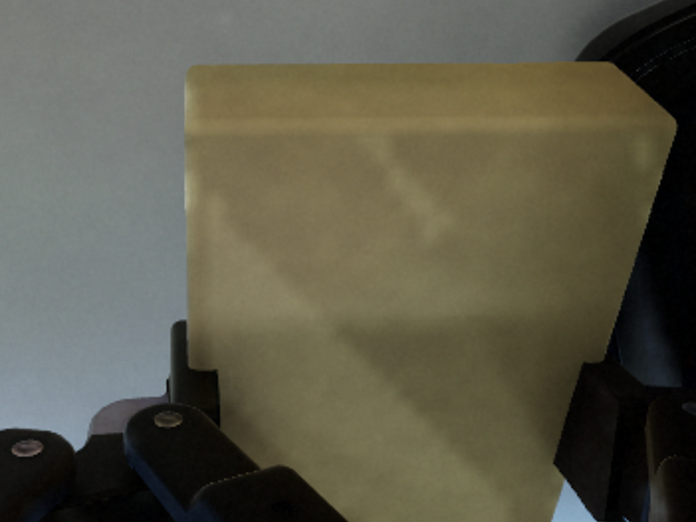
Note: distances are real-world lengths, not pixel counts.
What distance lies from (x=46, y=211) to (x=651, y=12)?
165 mm

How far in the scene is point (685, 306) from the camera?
0.941ft

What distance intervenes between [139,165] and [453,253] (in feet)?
0.42

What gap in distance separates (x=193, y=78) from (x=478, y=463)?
0.270 feet

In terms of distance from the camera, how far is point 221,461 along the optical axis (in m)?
0.11

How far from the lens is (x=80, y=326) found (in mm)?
264

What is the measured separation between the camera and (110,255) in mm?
251

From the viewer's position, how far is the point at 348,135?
119mm

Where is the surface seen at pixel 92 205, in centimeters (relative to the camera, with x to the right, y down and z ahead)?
(-7.3, -1.6, 24.0)

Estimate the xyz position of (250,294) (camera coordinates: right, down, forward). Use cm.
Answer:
(-1.5, 0.5, 13.1)

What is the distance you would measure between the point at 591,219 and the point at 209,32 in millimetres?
121

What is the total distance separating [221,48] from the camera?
0.723 ft

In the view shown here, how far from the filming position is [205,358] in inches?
5.36

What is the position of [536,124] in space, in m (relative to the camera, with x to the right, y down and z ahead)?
(0.025, -0.018, 0.123)

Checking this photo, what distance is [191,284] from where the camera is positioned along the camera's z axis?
0.422ft

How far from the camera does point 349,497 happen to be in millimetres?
158
